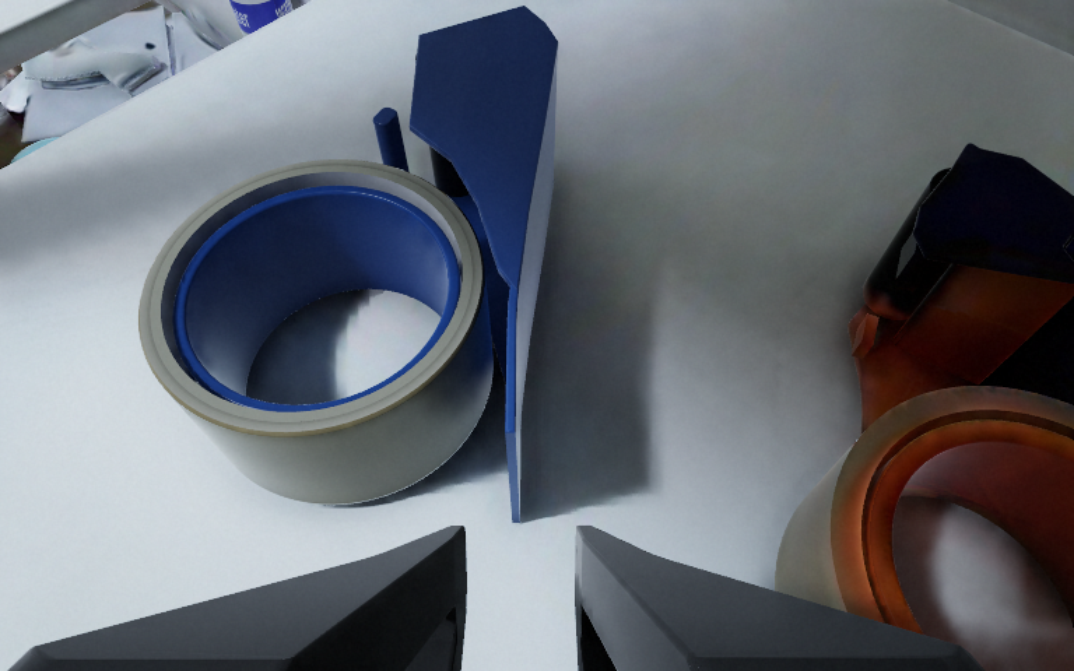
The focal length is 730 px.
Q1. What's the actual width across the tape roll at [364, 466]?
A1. Approx. 3.4 inches

